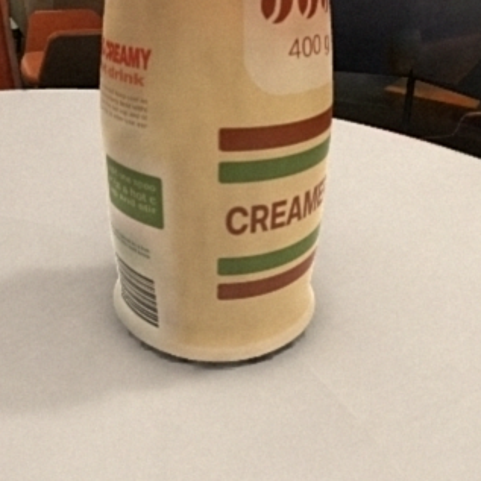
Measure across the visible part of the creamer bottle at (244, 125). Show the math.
Real size ≈ 6.7 cm
Edges: (100, 125), (331, 125)
Size in pixels = 331 - 100 = 231 px
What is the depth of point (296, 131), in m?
0.155
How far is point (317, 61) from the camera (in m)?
0.154
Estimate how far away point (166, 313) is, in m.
0.180
